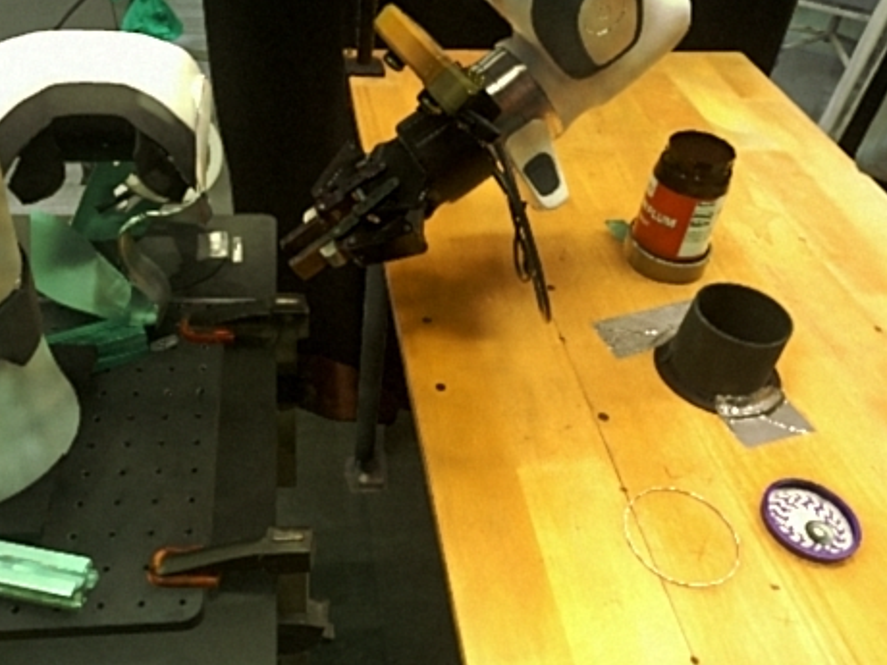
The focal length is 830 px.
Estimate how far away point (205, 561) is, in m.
0.528
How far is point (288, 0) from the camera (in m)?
1.262
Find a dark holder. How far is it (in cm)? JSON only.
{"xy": [727, 353], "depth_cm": 65.5}
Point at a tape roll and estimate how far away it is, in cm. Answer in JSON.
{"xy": [685, 274], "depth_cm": 79.3}
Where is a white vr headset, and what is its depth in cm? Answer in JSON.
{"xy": [66, 83], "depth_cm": 61.9}
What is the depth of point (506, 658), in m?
0.511
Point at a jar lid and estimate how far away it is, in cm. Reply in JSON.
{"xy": [779, 496], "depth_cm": 61.7}
